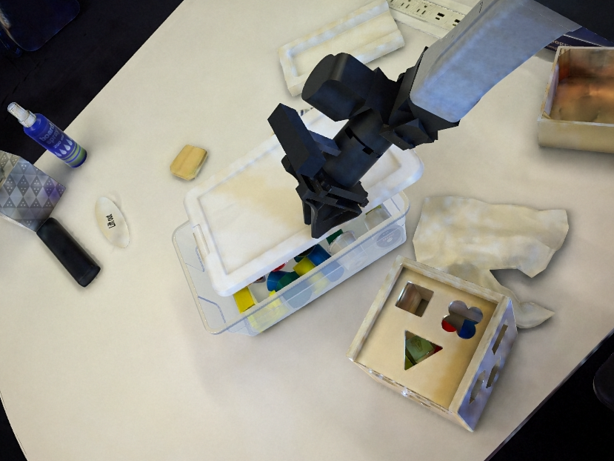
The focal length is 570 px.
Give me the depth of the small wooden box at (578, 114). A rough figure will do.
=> 85 centimeters
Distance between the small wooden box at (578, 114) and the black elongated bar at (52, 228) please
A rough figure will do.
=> 97 centimeters
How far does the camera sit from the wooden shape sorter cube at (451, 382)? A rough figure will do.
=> 63 centimeters
